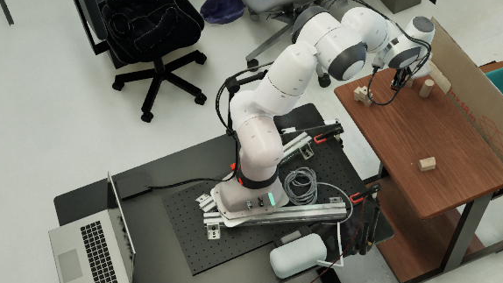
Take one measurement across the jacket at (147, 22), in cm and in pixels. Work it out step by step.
Real size ≈ 34.8 cm
Edges: (112, 37), (180, 9)
Size in the image = √((180 − 112)² + (37 − 9)²) = 74 px
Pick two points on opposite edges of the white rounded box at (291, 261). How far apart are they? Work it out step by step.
Real size ≈ 17.2 cm
Edges: (273, 269), (325, 247)
Size in the image = √((325 − 273)² + (269 − 247)²) = 56 px
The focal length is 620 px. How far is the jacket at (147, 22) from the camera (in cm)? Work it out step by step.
Depth = focal length × real size ÷ size in the image = 620 × 34.8 ÷ 74 = 291.6 cm
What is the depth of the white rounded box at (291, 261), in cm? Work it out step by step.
Depth = focal length × real size ÷ size in the image = 620 × 17.2 ÷ 56 = 190.4 cm
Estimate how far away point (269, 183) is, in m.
1.92
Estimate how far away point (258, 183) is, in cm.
189.9
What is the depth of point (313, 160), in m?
2.15
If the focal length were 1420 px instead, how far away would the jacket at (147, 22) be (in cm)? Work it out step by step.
Depth = focal length × real size ÷ size in the image = 1420 × 34.8 ÷ 74 = 667.8 cm
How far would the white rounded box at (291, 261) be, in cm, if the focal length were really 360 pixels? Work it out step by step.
Depth = focal length × real size ÷ size in the image = 360 × 17.2 ÷ 56 = 110.6 cm
